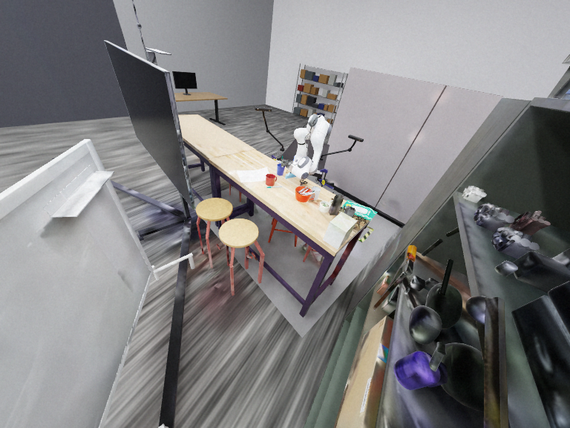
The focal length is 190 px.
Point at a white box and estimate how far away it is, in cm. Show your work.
Location: (344, 227)
Edge pixels: (330, 245), (347, 215)
Size in pixels = √((347 − 330)² + (245 − 215)²) = 34 px
Physical size ≈ 21.4 cm
Depth = focal length × physical size ÷ size in pixels = 190 × 21.4 ÷ 34 = 119.6 cm
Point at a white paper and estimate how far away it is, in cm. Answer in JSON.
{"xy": [249, 173], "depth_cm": 173.6}
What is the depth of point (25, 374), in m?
0.62
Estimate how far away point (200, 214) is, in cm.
168.9
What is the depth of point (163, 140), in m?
1.44
